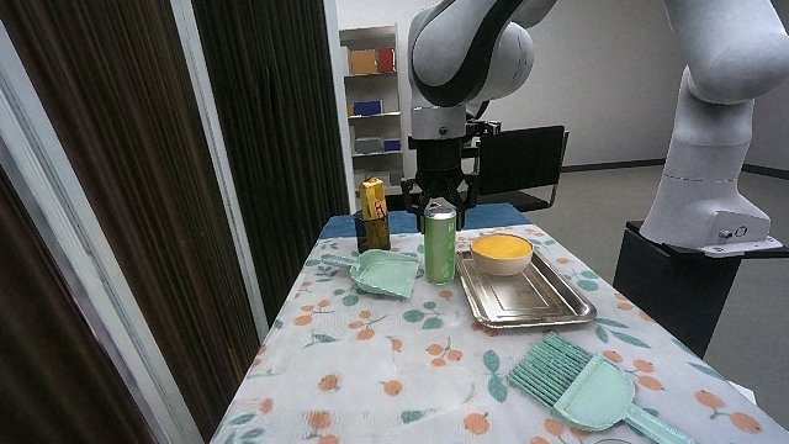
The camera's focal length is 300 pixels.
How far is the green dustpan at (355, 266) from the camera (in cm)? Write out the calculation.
Actual size: about 19.4 cm
Endpoints: (321, 260), (415, 278)
Size in pixels = sqrt((415 - 321)^2 + (278 - 260)^2) = 96 px
Distance from the camera = focal length * actual size / size in pixels = 300 * 19.4 / 96 = 60.6 cm
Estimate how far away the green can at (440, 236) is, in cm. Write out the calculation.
Actual size: about 14.8 cm
Endpoints: (440, 206), (440, 284)
Size in pixels = 284 - 206 = 78 px
Distance from the camera = focal length * actual size / size in pixels = 300 * 14.8 / 78 = 56.9 cm
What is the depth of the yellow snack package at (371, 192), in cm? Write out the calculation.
Actual size: about 9.7 cm
Endpoints: (369, 177), (375, 218)
Size in pixels = sqrt((375 - 369)^2 + (218 - 177)^2) = 41 px
Distance from the camera = focal length * actual size / size in pixels = 300 * 9.7 / 41 = 71.0 cm
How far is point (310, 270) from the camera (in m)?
0.665
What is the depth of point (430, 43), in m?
0.317
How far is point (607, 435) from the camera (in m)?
0.307
